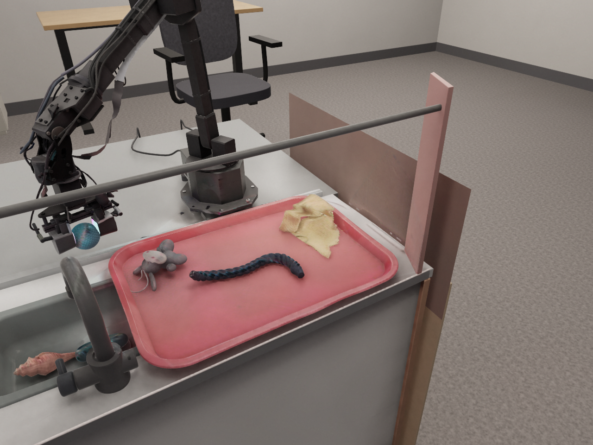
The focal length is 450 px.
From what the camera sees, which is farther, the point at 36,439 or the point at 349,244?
the point at 349,244

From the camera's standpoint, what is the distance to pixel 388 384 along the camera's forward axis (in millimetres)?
862

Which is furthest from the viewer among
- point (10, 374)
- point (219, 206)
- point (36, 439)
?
point (219, 206)

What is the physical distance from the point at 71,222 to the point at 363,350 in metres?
0.503

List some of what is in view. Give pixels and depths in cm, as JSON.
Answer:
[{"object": "dark blue twisted cord", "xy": [234, 272], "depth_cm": 70.7}, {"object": "yellow cloth", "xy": [318, 232], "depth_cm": 81.1}, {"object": "blue ball", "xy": [84, 238], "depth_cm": 67.5}, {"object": "tap knob", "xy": [64, 380], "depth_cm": 52.1}, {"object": "gray animal", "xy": [149, 267], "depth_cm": 69.6}]

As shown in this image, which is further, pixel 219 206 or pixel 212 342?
pixel 219 206

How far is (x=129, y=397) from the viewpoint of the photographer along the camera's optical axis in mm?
538

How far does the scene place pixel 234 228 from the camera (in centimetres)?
83.5

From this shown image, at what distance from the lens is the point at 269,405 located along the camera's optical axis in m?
0.703

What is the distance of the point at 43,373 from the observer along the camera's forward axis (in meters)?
0.626

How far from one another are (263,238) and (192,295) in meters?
0.181

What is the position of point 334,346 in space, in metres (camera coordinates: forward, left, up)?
(0.715, -0.060, -0.197)

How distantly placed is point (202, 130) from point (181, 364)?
0.441m

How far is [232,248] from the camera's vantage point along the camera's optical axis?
0.782 m

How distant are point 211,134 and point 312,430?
56.3cm

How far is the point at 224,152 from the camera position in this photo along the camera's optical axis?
82.4cm

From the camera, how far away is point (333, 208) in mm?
821

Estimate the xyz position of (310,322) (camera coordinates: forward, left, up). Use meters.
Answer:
(0.634, -0.020, -0.140)
